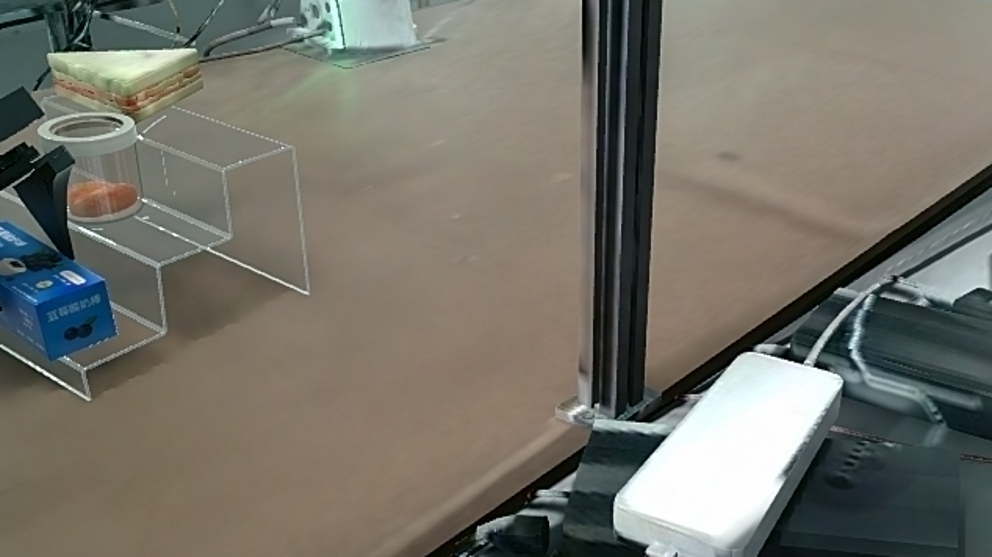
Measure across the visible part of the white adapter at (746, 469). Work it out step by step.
True size ≈ 8.9 cm
Opposite edges: (676, 428), (791, 495)
Size in pixels = √((791 - 676)² + (495 - 428)²) = 133 px
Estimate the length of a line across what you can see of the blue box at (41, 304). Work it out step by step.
True size ≈ 7.9 cm
Opposite edges: (21, 339), (69, 259)
Size in pixels = √((69 - 21)² + (339 - 259)²) = 93 px
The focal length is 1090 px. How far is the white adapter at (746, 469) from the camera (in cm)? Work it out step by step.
Depth = focal length · true size / size in pixels = 1090 · 8.9 / 133 = 72.9 cm
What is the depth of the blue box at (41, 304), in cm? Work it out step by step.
Depth = focal length · true size / size in pixels = 1090 · 7.9 / 93 = 92.6 cm
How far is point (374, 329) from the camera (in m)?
1.026
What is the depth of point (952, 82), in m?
1.691
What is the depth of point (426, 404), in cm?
92.2
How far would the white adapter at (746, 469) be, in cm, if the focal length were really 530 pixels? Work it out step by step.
Depth = focal length · true size / size in pixels = 530 · 8.9 / 133 = 35.5 cm
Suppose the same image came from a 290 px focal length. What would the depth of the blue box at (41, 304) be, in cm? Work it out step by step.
Depth = focal length · true size / size in pixels = 290 · 7.9 / 93 = 24.6 cm
